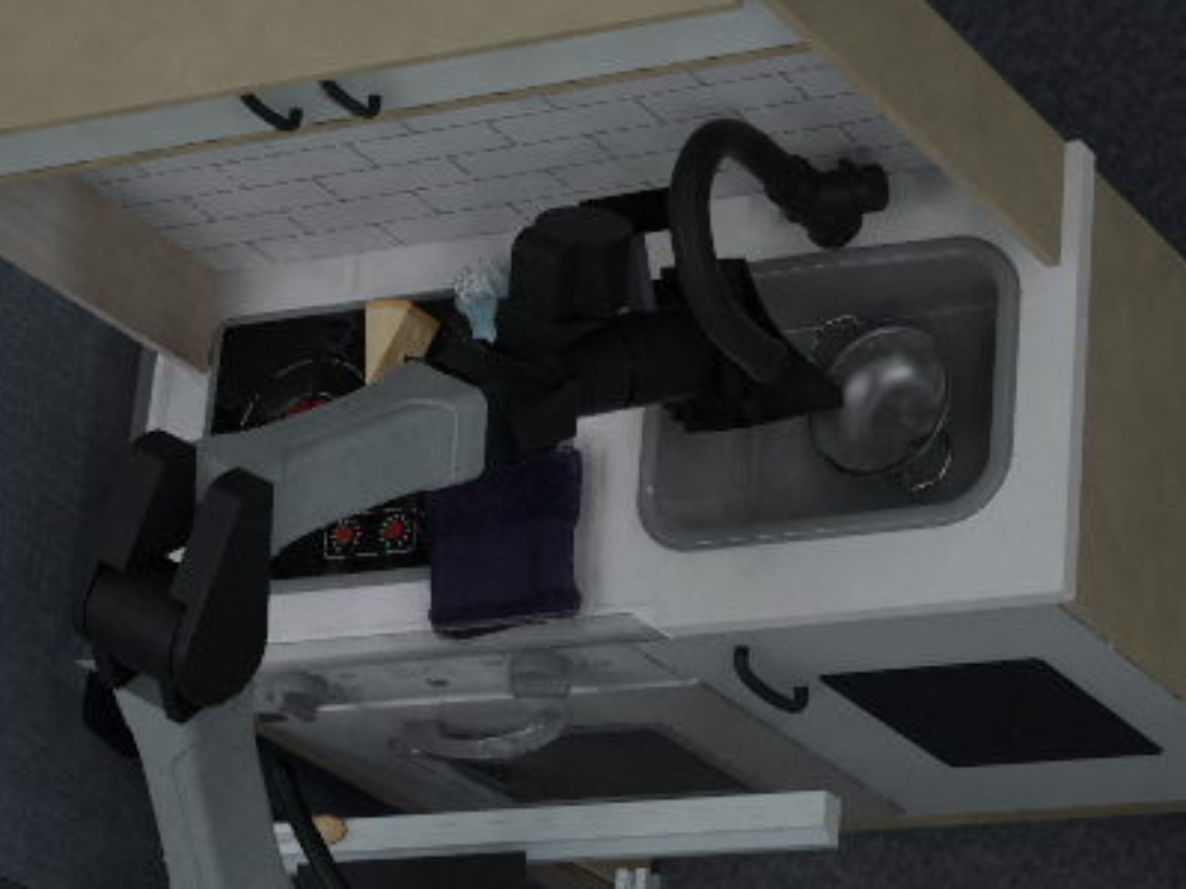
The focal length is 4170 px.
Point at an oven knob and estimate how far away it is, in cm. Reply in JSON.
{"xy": [295, 700], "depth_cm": 268.1}
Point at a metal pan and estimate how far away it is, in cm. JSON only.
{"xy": [887, 405], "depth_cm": 252.2}
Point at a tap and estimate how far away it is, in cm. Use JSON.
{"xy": [863, 185], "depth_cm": 246.2}
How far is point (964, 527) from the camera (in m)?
2.406
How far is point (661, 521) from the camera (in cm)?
251.0
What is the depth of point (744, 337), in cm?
238.2
